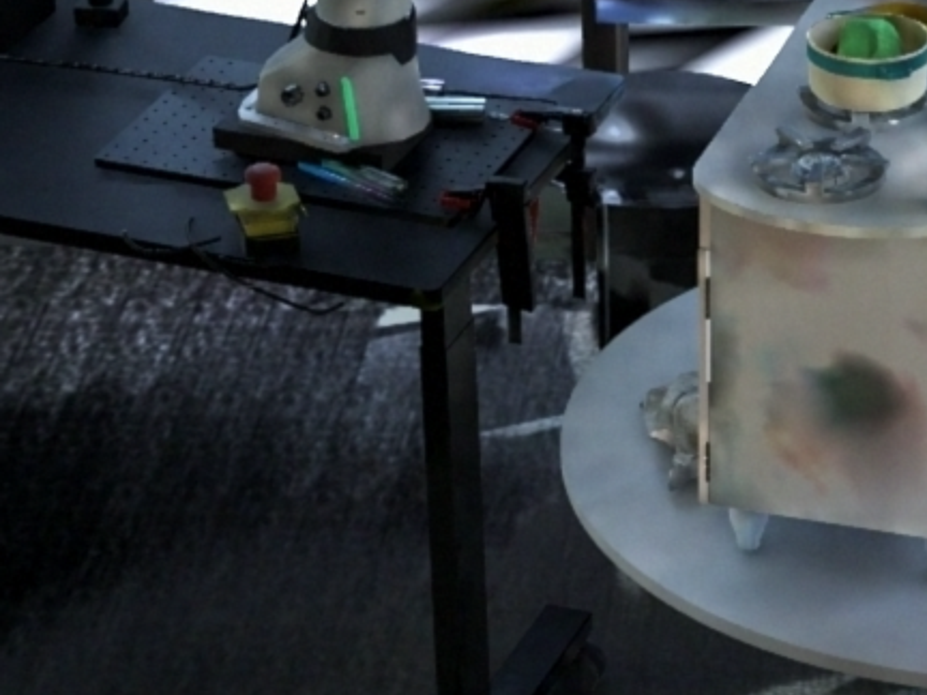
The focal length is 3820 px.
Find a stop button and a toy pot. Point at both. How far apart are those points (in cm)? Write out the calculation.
Stop button: at (256, 217), depth: about 427.4 cm
Toy pot: at (910, 71), depth: about 376.8 cm
Gap in the image plane: about 71.1 cm
Depth gap = 427.4 - 376.8 = 50.6 cm
Total distance = sqrt(gap in the image plane^2 + depth gap^2) = sqrt(71.1^2 + 50.6^2) = 87.3 cm
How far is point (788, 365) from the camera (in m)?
3.844
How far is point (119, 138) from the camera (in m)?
4.516
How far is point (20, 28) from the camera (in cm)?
477.1
